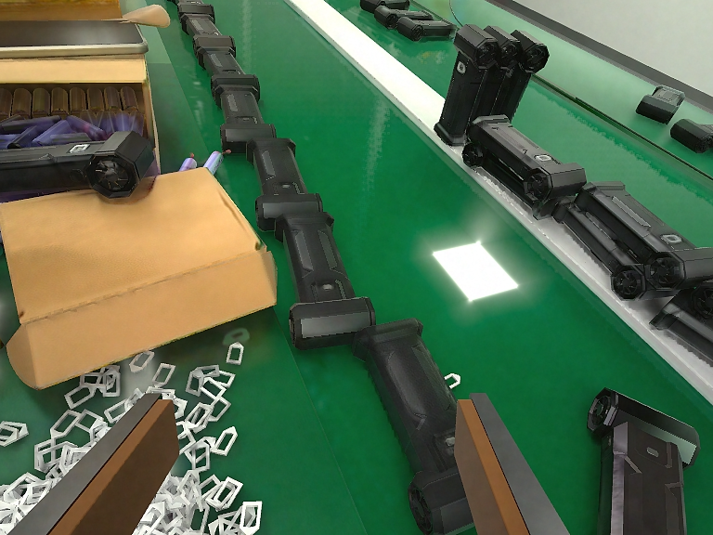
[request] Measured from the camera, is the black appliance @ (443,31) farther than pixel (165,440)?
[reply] Yep.
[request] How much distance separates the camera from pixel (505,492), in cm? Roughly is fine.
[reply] Approx. 7 centimetres.
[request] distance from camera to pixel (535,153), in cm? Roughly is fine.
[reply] Approx. 54 centimetres.
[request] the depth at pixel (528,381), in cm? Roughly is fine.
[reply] Approx. 39 centimetres.
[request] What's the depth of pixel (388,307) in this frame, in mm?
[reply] Approx. 428 millimetres.
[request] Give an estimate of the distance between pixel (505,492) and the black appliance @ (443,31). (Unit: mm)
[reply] Approx. 1259 millimetres.
